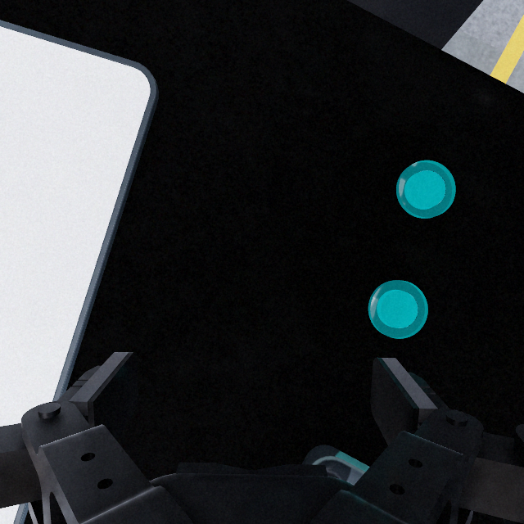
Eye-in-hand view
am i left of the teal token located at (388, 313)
Yep.
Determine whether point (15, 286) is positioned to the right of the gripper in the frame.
Nope.
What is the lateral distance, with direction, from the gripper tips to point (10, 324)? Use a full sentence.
The off-center distance of point (10, 324) from the gripper centerline is 12 cm left.
